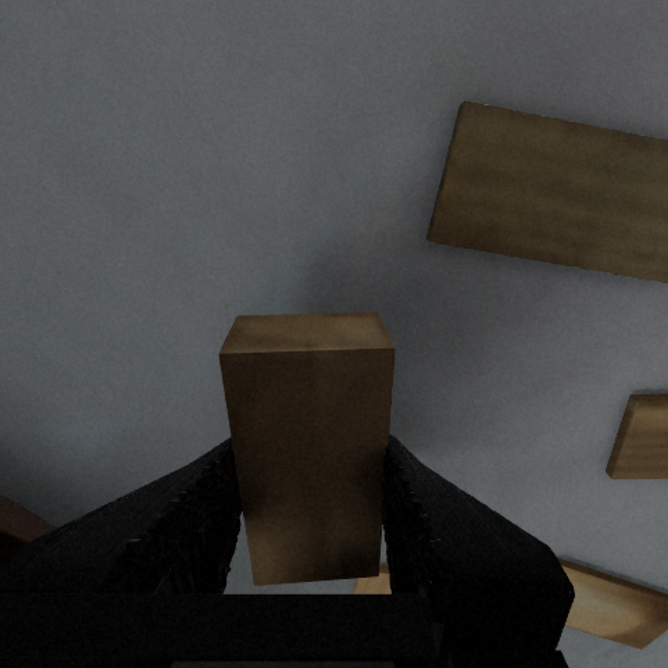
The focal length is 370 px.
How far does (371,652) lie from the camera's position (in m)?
0.05

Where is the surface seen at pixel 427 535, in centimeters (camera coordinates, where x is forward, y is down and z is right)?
(6.9, 3.8, 1.8)

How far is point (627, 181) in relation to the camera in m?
0.13

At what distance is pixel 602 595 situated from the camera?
8.61 inches

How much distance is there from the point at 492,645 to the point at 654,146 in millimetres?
158

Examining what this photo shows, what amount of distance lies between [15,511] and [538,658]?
256mm

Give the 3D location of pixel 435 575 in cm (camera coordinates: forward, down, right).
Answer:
(6.3, 4.2, 1.8)

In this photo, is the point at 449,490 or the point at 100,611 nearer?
the point at 100,611

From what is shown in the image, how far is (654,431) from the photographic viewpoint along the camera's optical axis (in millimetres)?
172

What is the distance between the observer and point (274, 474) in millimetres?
118

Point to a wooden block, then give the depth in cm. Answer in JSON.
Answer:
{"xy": [311, 407], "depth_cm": 10.8}

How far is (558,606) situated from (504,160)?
12.8cm

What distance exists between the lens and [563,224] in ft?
0.45

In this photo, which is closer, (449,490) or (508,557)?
(508,557)

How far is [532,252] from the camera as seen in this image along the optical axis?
0.14m

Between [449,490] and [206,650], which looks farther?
[449,490]

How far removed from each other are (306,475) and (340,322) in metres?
0.05

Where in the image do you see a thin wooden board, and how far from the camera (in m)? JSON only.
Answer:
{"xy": [620, 184], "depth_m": 0.131}

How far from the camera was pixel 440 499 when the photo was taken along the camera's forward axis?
0.264ft
